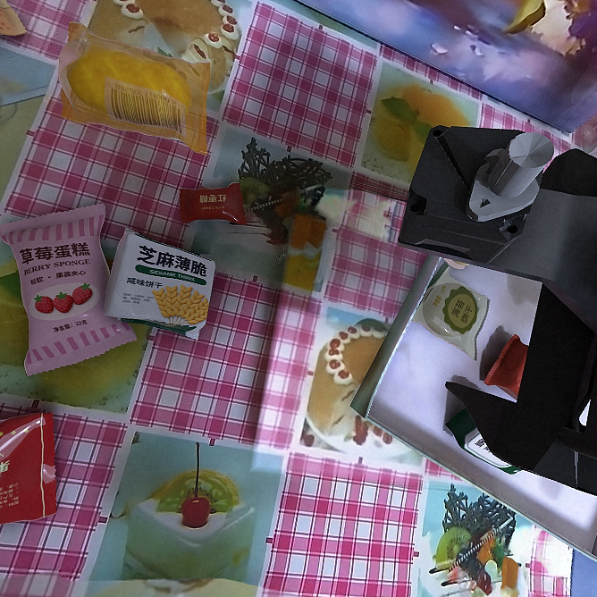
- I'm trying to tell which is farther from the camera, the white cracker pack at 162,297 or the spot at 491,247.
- The white cracker pack at 162,297 is further away.
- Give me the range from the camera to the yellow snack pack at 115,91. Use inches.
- I'd say 8.5 in.
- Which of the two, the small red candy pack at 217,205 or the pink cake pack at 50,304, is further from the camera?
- The small red candy pack is the more distant one.
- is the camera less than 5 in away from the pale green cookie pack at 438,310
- No
